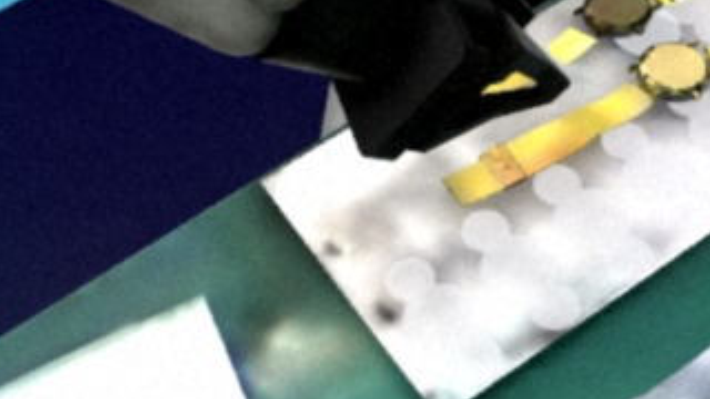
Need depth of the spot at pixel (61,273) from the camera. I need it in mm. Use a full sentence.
The camera sees the spot at pixel (61,273) at a depth of 1409mm.

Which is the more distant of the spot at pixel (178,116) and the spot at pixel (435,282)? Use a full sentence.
Depth comparison of the spot at pixel (178,116) and the spot at pixel (435,282): the farther is the spot at pixel (178,116).

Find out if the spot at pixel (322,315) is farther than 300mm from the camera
Yes

